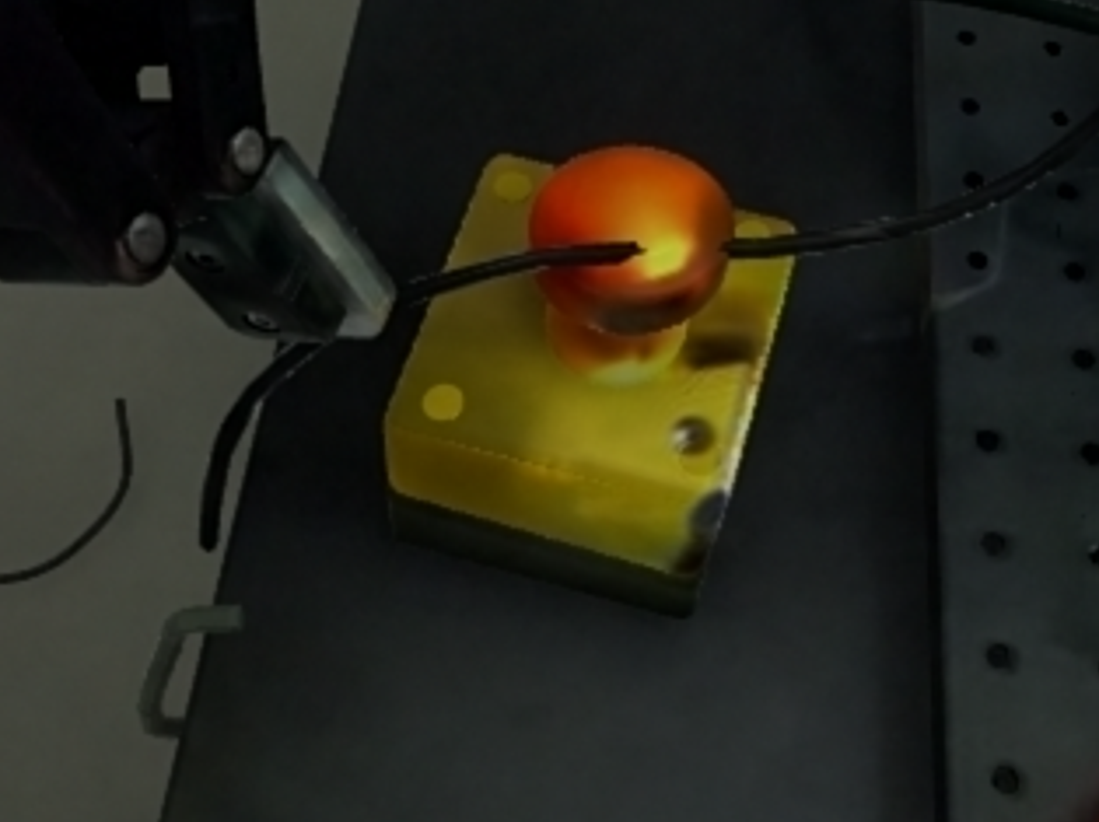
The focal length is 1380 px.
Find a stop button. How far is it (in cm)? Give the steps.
Location: (533, 372)
Endpoints: (427, 317), (751, 407)
Size in the image = sqrt((751 - 427)^2 + (407 - 317)^2) = 336 px
True size ≈ 6.9 cm
Depth = focal length * true size / size in the image = 1380 * 6.9 / 336 = 28.3 cm
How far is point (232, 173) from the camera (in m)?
0.16
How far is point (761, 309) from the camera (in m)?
0.29
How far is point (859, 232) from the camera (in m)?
0.27
